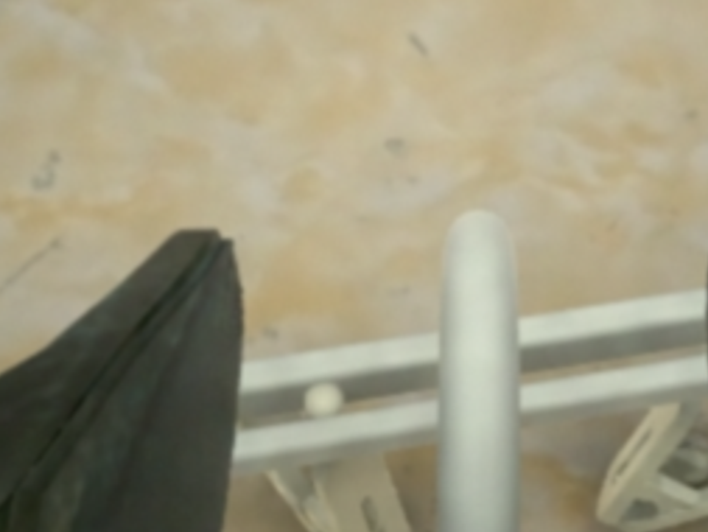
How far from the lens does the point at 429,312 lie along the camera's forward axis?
13.27 inches

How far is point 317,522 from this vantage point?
288 millimetres

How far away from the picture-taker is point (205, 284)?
13.6 cm

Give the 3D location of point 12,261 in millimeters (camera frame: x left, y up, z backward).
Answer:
(74, 1, -351)

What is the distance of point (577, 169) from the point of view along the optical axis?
0.35 m

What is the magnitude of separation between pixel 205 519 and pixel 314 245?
0.21 m

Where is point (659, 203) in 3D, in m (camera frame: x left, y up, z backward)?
(-0.068, 0.014, -0.349)

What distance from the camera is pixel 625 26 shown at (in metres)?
0.38

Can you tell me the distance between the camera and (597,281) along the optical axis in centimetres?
33.8

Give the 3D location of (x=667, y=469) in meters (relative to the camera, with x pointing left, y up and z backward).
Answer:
(-0.058, -0.038, -0.292)

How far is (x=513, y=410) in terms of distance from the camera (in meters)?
0.13

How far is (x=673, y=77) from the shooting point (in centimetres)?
36.9

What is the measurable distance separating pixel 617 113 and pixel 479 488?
0.25 m

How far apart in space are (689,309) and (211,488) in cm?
12.7

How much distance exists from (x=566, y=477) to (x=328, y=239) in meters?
0.08

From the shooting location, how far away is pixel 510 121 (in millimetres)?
364
